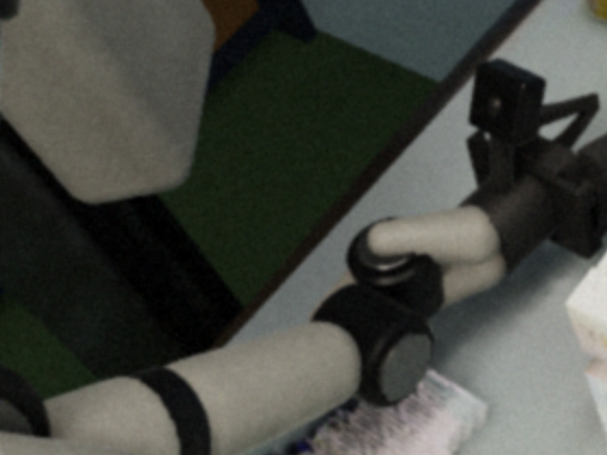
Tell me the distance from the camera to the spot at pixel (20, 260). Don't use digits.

Nine hundred sixty-four millimetres.

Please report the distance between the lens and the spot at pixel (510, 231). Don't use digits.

Seven hundred forty-eight millimetres.

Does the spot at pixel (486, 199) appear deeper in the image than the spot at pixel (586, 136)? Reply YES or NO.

NO.

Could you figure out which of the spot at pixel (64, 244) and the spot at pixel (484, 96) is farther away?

The spot at pixel (64, 244).

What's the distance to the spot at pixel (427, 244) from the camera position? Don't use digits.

Seven hundred forty-three millimetres.

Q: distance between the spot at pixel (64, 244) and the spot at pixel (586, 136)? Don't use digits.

Four hundred fifteen millimetres.

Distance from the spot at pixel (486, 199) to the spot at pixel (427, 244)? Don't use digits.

Fifty-two millimetres.

